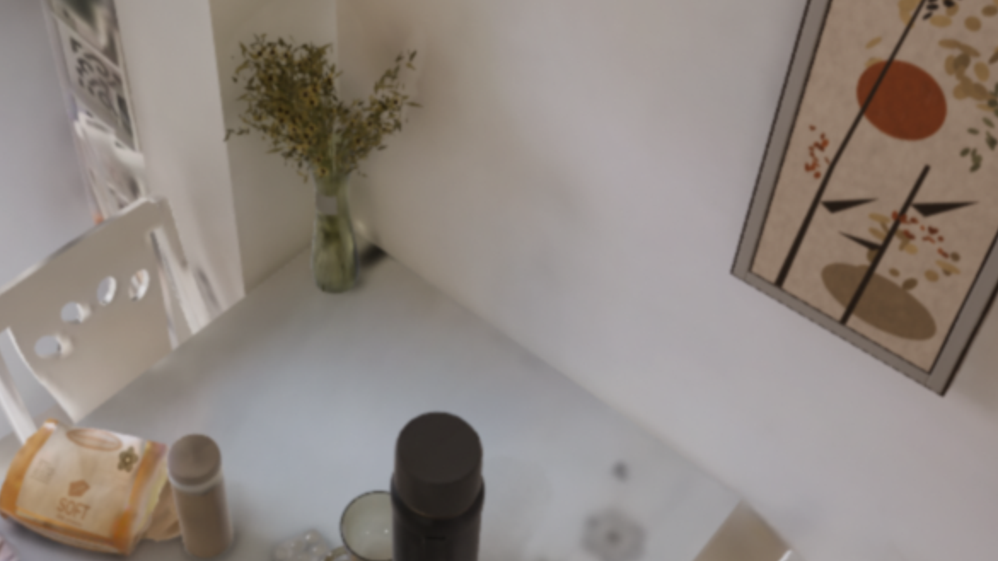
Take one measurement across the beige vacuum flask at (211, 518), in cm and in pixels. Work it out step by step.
Physical size ≈ 6.9 cm
Edge pixels: (179, 525), (230, 515)
Size in the image = √((230 - 179)² + (525 - 515)²) = 52 px
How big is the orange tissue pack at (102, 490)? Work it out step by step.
Physical size ≈ 21.6 cm
Edge pixels: (8, 469), (156, 503)
Size in the image = √((156 - 8)² + (503 - 469)²) = 152 px
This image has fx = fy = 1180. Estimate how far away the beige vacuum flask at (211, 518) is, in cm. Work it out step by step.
Depth = focal length · physical size / size in the image = 1180 · 6.9 / 52 = 156.6 cm
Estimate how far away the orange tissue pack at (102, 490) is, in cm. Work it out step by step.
Depth = focal length · physical size / size in the image = 1180 · 21.6 / 152 = 167.7 cm
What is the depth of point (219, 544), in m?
1.60
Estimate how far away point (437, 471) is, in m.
1.26
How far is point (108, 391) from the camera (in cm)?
196.1
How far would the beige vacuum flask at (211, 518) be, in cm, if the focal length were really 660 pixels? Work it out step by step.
Depth = focal length · physical size / size in the image = 660 · 6.9 / 52 = 87.6 cm
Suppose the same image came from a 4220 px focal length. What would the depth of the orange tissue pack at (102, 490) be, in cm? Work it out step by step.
Depth = focal length · physical size / size in the image = 4220 · 21.6 / 152 = 599.7 cm
